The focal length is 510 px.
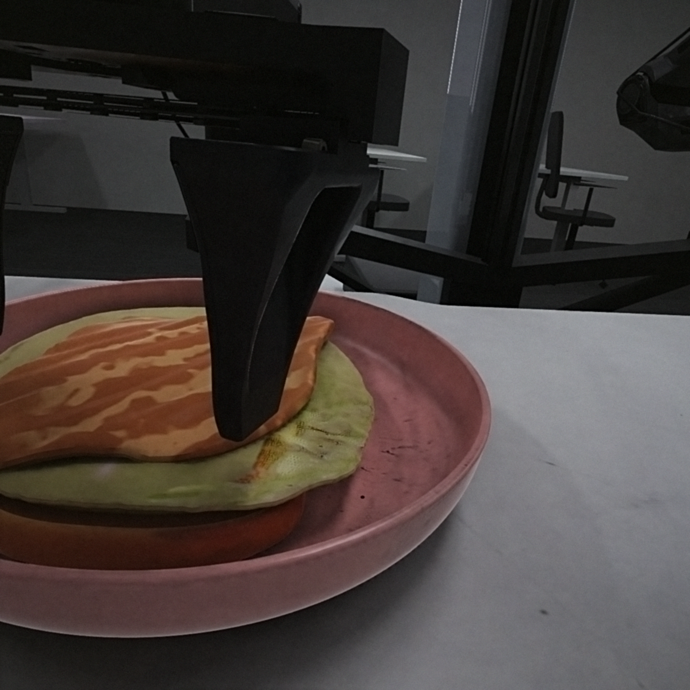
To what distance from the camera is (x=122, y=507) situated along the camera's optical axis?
13.0 cm

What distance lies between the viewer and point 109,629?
0.105 metres

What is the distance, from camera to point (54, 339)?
220mm

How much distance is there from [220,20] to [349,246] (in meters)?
0.475

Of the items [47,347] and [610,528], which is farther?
[47,347]

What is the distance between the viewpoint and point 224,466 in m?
0.148

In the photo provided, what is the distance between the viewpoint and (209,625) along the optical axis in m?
0.108

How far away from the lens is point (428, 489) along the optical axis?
172mm

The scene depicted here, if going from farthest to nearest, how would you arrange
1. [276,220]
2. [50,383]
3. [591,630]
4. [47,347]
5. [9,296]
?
[9,296] > [47,347] > [50,383] > [591,630] > [276,220]

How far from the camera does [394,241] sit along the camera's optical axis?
22.83 inches

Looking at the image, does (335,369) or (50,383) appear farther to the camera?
(335,369)

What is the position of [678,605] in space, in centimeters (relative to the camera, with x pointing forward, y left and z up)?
(15.0, -9.7, -7.6)

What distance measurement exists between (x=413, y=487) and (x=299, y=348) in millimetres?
76

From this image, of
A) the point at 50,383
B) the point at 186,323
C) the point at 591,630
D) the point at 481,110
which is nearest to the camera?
the point at 591,630

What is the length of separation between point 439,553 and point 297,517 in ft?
0.150

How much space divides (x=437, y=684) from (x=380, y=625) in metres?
0.019

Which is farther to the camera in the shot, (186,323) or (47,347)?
(186,323)

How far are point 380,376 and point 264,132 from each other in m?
0.162

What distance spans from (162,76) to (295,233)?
0.049 m

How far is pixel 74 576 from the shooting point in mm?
97

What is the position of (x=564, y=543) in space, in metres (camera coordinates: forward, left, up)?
(0.169, -0.072, -0.065)

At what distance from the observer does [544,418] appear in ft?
0.810

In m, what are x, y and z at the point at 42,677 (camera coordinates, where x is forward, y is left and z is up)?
(0.115, 0.068, -0.074)
